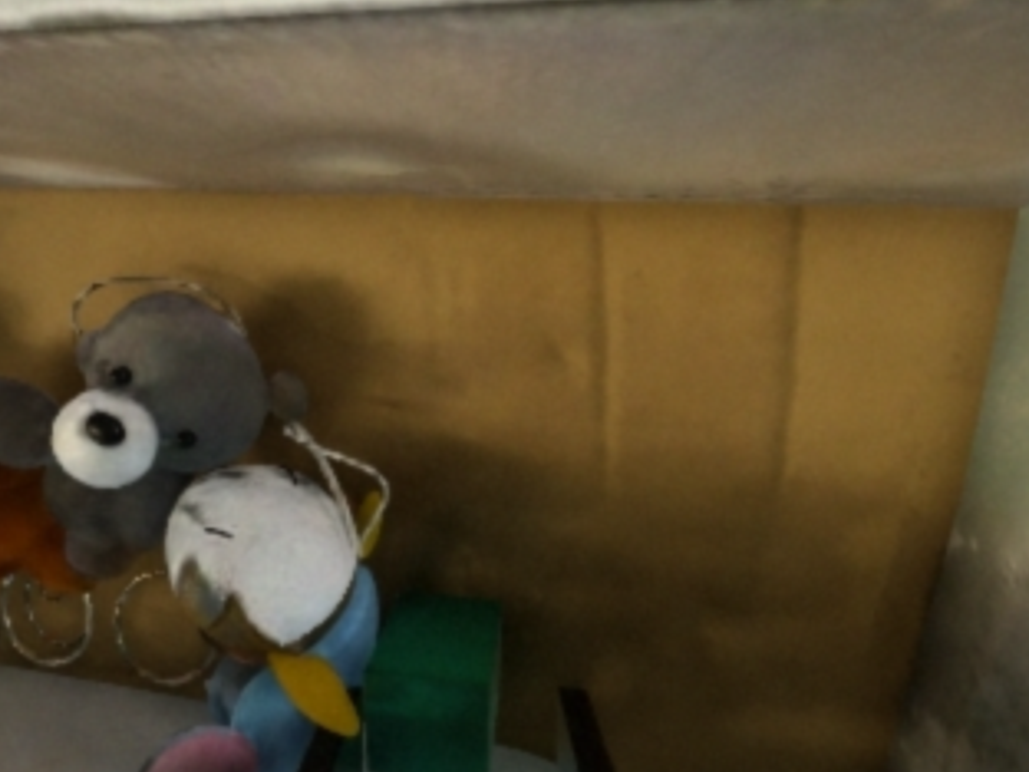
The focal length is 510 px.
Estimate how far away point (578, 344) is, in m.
0.116
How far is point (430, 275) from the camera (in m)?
0.121
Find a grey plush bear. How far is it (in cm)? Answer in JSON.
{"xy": [110, 506], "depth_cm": 10.9}
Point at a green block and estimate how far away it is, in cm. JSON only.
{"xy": [453, 674], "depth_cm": 11.5}
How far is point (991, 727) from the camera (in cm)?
9.5
